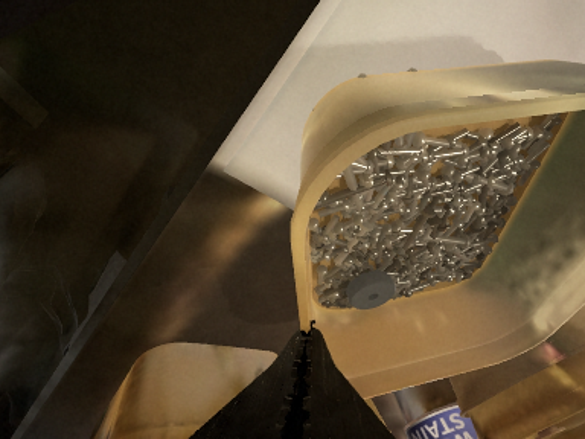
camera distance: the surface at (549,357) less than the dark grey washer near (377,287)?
no
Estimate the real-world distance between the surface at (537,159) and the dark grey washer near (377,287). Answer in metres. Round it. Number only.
0.11
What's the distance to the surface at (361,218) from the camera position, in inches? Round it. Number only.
6
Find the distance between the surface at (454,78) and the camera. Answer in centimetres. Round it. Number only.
10
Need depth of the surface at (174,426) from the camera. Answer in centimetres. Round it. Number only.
20
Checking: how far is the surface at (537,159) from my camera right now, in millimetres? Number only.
151
